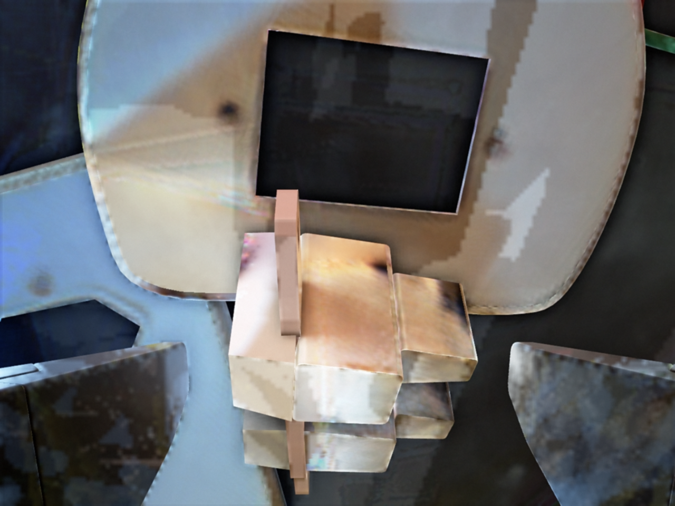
farther from camera (the spot at 128,173 vs the electrical socket near 305,356): The spot at 128,173
camera range to the spot at 637,245: 16cm
the spot at 333,431 distance to camera: 14cm
straight-line distance the electrical socket near 305,356 to the spot at 333,431: 3cm
the spot at 218,219 camera depth: 14cm
lens-to-spot at 622,179 distance: 15cm
